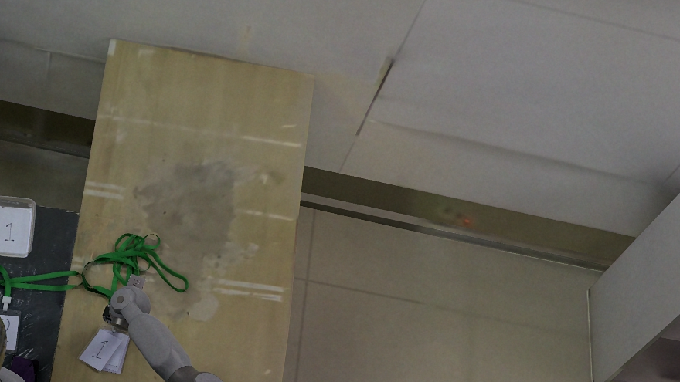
[request] When you look at this photo, can you tell me which of the two, the point at (308, 157) or the white badge near (103, 356), is positioned farther away from the camera that took it?
[A] the point at (308, 157)
[B] the white badge near (103, 356)
[reply] A
[request] Quick check: how far is the white badge near (103, 356) from the clear plastic tray near (15, 214)?
[A] 0.47 m
[B] 1.62 m
[C] 0.87 m
[D] 0.25 m
[reply] A
[request] what is distance of the clear plastic tray near (15, 214) to the camera
[A] 7.13 m
[B] 1.86 m
[C] 3.64 m
[D] 13.96 m
[reply] C
[request] Has the point at (254, 211) got more than 5.2 m of space between it and the camera?
[A] No
[B] Yes
[reply] A
[request] Give me the depth of the point at (2, 92).
[A] 2.18 m
[B] 1.11 m
[C] 0.56 m
[D] 4.29 m
[reply] D
[request] Find the distance between the point at (308, 157) and the point at (181, 52).
[A] 0.64 m
[B] 0.36 m
[reply] A
[request] What is the depth value of the point at (294, 203)?
[A] 2.20 m
[B] 6.84 m
[C] 1.25 m
[D] 3.88 m
[reply] D
